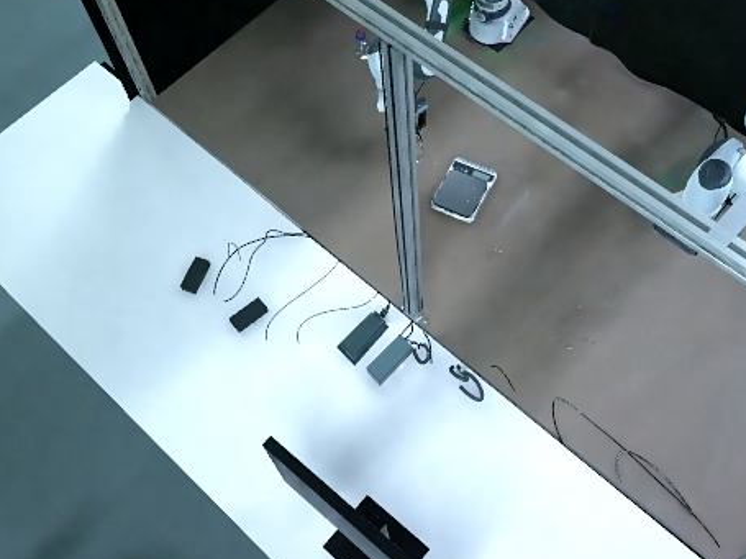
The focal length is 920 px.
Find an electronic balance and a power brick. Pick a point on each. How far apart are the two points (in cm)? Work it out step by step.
Electronic balance: at (468, 181), depth ≈ 287.3 cm
Power brick: at (199, 264), depth ≈ 278.7 cm
Gap across the image ≈ 86.6 cm
Depth gap = 287.3 − 278.7 = 8.6 cm
Distance = √(gap across the image² + depth gap²) = √(86.6² + 8.6²) = 87.0 cm
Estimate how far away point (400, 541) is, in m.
2.400
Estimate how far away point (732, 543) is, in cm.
236.8
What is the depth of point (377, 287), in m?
2.755
